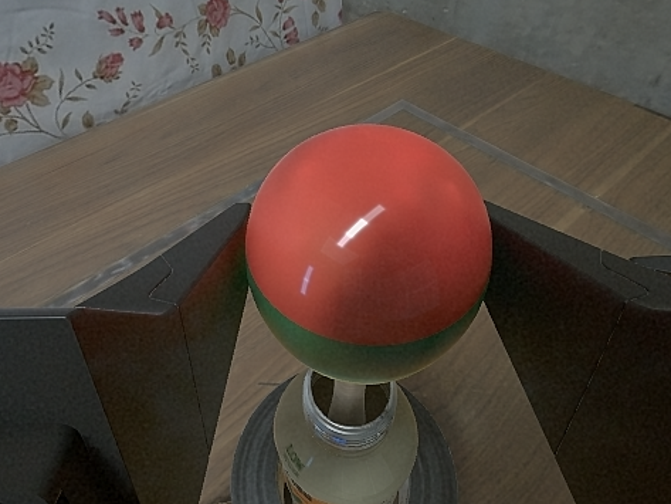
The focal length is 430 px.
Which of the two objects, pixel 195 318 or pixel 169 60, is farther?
pixel 169 60

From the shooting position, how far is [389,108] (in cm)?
60.1

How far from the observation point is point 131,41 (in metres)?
0.56

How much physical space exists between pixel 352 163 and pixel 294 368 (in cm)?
30.7

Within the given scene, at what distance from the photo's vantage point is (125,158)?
0.53 meters

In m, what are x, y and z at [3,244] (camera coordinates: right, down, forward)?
(-0.360, -0.008, 0.437)

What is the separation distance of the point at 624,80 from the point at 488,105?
180 millimetres

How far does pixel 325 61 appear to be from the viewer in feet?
2.26

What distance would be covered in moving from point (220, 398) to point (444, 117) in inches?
22.46

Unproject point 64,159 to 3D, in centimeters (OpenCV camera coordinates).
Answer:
(-35.5, -12.1, 52.7)

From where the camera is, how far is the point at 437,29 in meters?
0.76

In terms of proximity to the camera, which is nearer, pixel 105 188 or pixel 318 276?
pixel 318 276

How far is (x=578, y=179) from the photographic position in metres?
0.51

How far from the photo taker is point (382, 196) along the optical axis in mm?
75

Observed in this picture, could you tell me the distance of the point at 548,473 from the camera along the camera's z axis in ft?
1.06

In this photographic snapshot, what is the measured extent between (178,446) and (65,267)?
43.5 cm

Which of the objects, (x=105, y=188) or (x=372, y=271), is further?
(x=105, y=188)
